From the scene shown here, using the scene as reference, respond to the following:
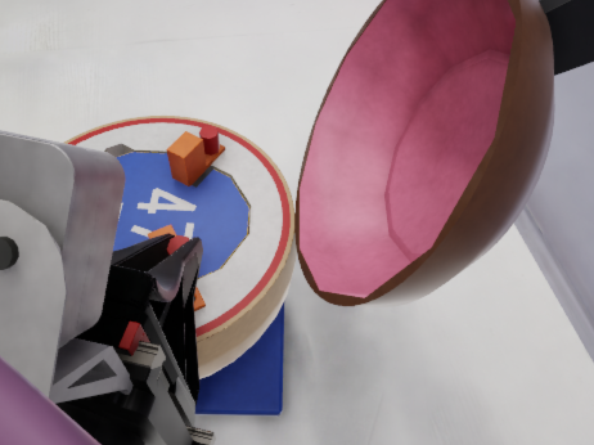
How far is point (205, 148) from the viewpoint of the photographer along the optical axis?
1.194 ft

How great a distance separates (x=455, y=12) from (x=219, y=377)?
1.012 ft

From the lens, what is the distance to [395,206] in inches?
13.11

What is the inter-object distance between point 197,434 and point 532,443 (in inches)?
12.46

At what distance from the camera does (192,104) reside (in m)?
0.62

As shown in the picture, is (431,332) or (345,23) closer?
(431,332)

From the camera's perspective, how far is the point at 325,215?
0.35 m

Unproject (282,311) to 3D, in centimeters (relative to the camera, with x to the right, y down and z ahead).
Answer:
(-1.3, 7.6, 45.8)

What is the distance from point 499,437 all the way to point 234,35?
21.96 inches

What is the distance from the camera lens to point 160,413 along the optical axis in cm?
15.4

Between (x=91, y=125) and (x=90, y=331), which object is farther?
(x=91, y=125)

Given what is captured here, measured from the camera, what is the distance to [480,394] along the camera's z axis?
0.44 m

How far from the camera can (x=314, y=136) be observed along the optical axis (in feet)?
1.18

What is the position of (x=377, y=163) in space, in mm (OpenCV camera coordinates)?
(53, -39, 353)

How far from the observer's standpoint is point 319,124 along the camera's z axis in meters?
0.36

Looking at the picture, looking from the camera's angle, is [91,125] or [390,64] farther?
[91,125]

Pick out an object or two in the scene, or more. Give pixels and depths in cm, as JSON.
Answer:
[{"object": "clip", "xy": [190, 165], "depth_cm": 34.3}]

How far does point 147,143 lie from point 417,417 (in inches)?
11.54
